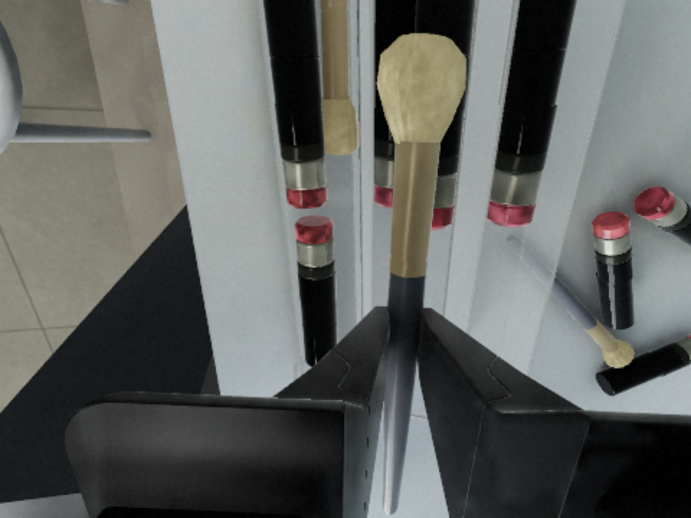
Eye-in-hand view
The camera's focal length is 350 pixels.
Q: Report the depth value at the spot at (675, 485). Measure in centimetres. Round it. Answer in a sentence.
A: Seen from the camera, the spot at (675, 485) lies at a depth of 3 cm.
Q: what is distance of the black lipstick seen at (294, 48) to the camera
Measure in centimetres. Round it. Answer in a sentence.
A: The camera sees the black lipstick seen at (294, 48) at a depth of 13 cm.
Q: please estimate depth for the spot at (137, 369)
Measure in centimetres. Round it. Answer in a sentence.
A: The z-distance from the camera to the spot at (137, 369) is 34 cm.
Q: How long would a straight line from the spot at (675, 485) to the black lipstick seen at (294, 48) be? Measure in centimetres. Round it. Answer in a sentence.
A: Taking depth into account, the spot at (675, 485) and the black lipstick seen at (294, 48) are 14 cm apart.
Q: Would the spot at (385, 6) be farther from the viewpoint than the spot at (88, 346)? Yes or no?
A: No
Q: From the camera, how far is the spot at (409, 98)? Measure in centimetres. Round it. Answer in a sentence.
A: The spot at (409, 98) sits 8 cm from the camera.
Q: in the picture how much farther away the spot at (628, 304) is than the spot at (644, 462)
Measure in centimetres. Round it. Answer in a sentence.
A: The camera's distance to the spot at (628, 304) is greater than its distance to the spot at (644, 462) by 17 cm.
